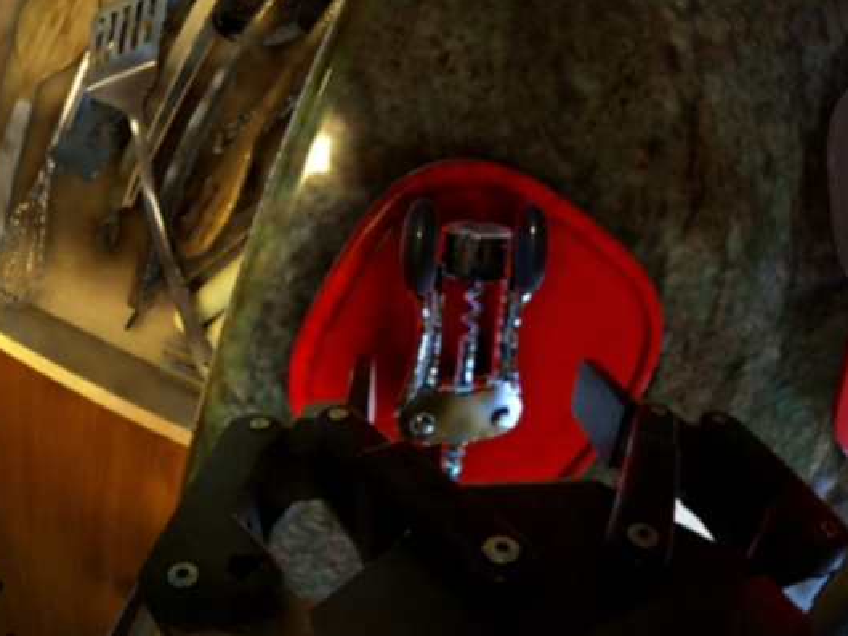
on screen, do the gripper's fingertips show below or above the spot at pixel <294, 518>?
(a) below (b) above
(b)
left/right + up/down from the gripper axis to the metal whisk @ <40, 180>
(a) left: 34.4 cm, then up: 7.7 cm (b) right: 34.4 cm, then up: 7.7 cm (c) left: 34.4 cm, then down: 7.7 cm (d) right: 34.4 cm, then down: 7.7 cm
(a)
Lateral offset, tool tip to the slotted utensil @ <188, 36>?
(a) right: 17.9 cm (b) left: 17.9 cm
(b)
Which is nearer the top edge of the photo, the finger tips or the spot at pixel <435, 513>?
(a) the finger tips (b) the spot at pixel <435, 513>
(a)
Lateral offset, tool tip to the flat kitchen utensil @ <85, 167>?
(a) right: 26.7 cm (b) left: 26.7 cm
(b)
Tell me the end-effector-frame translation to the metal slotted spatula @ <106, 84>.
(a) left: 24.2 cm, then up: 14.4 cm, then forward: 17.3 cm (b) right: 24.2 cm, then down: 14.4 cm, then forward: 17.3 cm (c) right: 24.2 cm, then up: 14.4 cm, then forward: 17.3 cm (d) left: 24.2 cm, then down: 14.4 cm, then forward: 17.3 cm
(a)
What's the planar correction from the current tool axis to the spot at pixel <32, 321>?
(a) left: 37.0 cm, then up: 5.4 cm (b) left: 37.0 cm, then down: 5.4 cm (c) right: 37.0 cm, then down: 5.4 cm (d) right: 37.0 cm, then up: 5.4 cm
(b)
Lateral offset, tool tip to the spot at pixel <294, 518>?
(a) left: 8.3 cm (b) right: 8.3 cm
(a)
